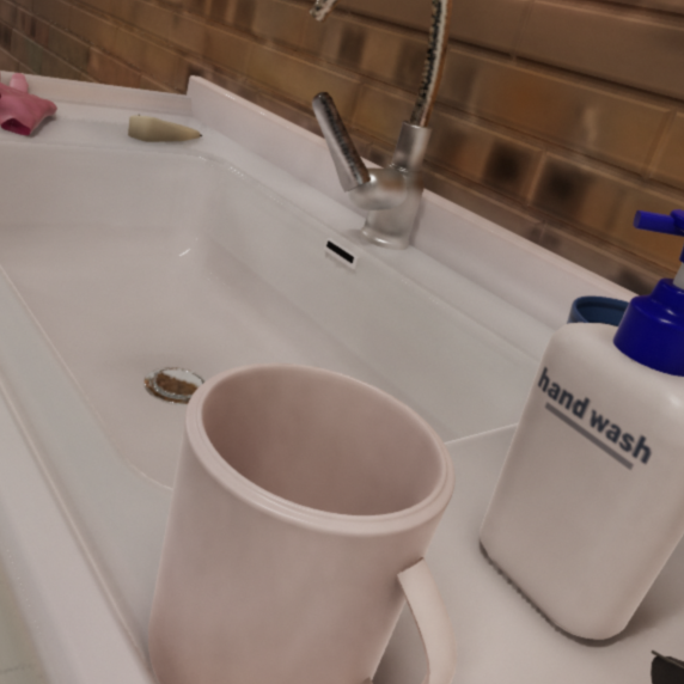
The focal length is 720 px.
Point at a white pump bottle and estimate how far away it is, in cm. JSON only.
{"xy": [586, 554], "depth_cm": 27.7}
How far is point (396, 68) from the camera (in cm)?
78.9
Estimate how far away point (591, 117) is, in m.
0.61
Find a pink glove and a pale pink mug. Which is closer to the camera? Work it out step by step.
Pink glove: at (18, 118), depth ~ 76.3 cm
Pale pink mug: at (273, 651), depth ~ 19.7 cm
Comparison: 19.7 < 76.3
Closer to the camera: pale pink mug
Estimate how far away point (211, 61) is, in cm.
109.1
